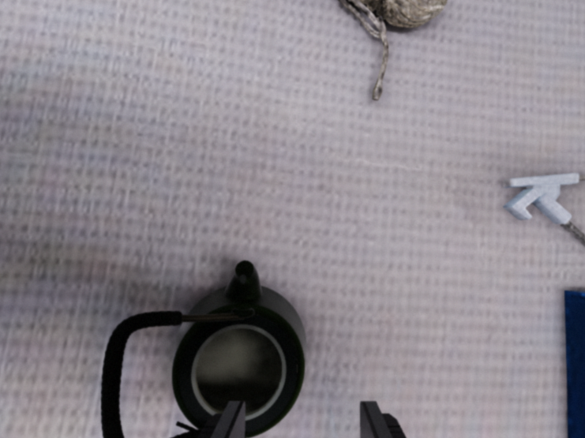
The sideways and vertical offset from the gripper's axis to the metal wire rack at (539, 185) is 8.2 inches right and 5.1 inches up.
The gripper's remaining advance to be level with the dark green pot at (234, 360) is 4.8 inches.
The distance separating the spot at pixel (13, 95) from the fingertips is 12.2 inches.
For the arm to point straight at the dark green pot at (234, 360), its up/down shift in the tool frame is 0.4 inches down.
